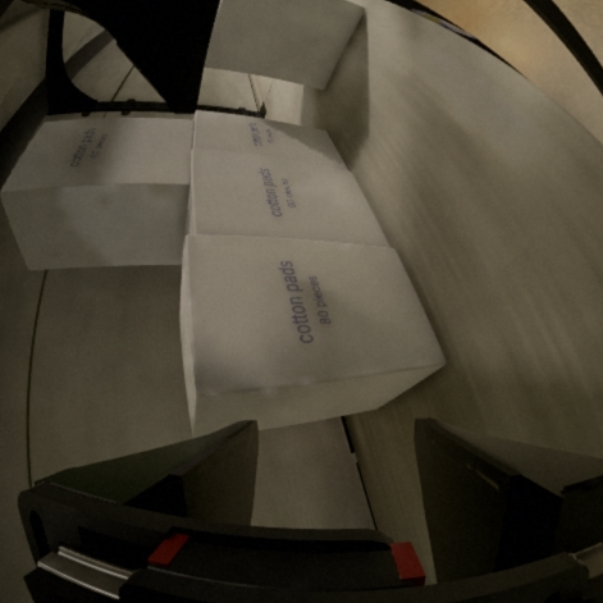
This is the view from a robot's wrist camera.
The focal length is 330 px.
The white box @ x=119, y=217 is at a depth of 0.22 m.
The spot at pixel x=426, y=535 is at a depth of 0.19 m.
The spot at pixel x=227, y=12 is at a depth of 0.24 m.
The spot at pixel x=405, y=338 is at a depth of 0.19 m.
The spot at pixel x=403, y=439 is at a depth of 0.23 m.
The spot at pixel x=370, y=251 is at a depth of 0.23 m.
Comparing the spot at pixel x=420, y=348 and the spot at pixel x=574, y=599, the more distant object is the spot at pixel x=420, y=348.
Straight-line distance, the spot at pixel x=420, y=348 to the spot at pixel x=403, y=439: 0.09 m.
